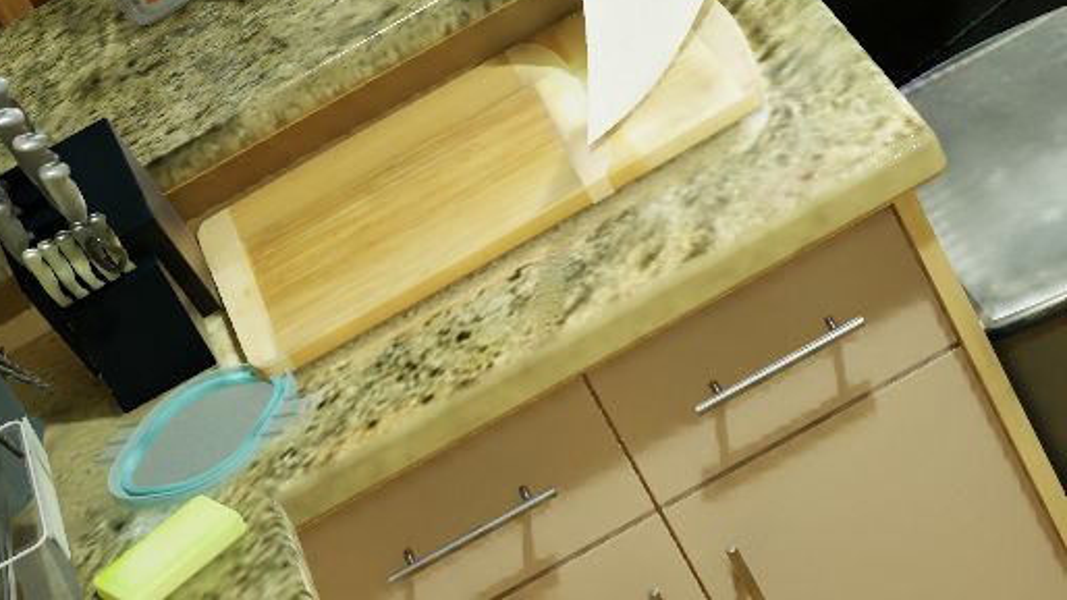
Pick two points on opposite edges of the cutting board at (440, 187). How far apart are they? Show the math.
Real size ≈ 49.2 cm
Edges: (226, 308), (735, 23)
Size in the image = sqrt((735 - 226)^2 + (308 - 23)^2) = 583 px
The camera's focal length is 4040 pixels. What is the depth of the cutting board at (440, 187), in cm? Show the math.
Depth = focal length * real size / size in the image = 4040 * 49.2 / 583 = 340.9 cm
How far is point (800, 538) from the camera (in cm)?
328.8
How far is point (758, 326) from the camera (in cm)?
320.6
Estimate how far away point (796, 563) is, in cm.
329.6
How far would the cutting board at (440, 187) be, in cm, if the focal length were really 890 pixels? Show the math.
Depth = focal length * real size / size in the image = 890 * 49.2 / 583 = 75.1 cm
